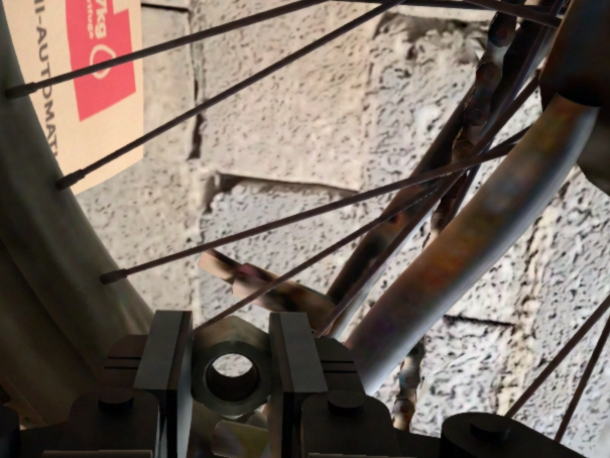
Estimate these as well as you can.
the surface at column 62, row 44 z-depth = 77.5 cm
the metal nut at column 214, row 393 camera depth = 15.0 cm
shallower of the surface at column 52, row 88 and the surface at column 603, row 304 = The surface at column 603, row 304
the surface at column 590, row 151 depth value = 17.7 cm
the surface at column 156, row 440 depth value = 10.6 cm
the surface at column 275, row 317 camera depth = 15.2 cm
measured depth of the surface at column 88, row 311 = 26.4 cm
